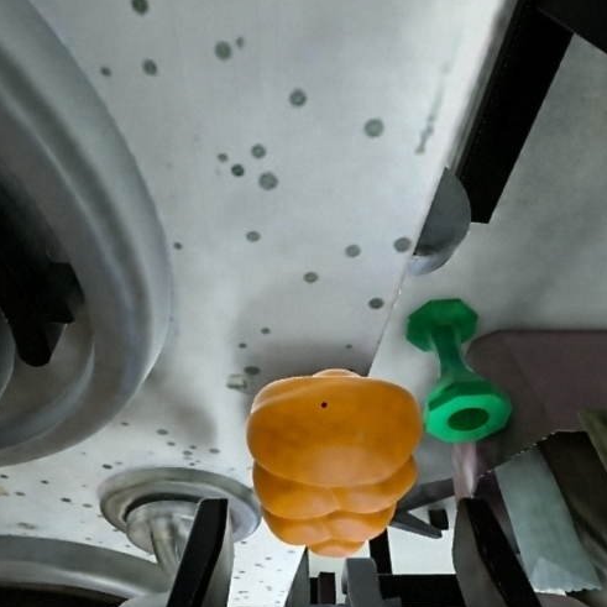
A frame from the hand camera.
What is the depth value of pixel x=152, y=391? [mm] 117 millimetres
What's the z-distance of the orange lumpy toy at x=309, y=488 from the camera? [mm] 101 millimetres
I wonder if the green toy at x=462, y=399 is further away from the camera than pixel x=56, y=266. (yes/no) Yes
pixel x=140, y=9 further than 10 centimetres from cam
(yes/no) No
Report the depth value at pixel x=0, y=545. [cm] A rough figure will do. 17 centimetres
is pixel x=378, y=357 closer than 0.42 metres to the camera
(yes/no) No
